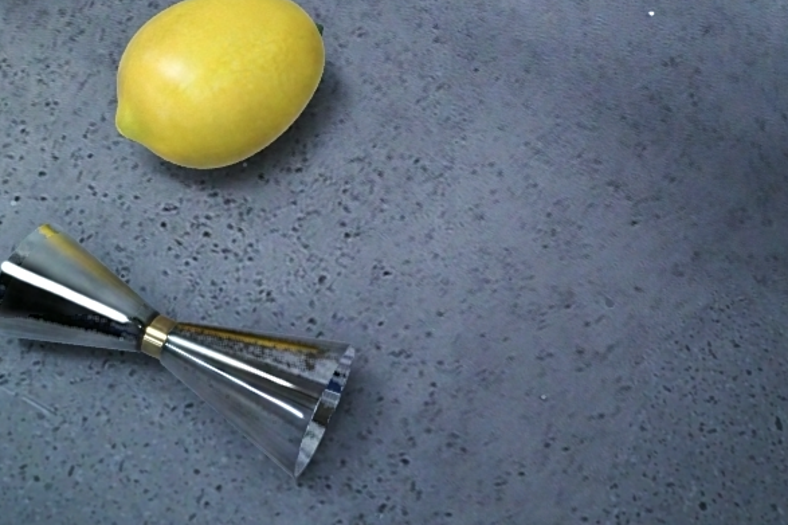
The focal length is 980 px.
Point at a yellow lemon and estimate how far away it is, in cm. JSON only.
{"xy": [234, 47], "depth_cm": 36.6}
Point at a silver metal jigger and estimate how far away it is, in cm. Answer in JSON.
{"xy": [51, 300], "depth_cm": 32.1}
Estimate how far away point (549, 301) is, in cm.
39.0
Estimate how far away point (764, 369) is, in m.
0.39
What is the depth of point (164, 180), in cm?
39.4
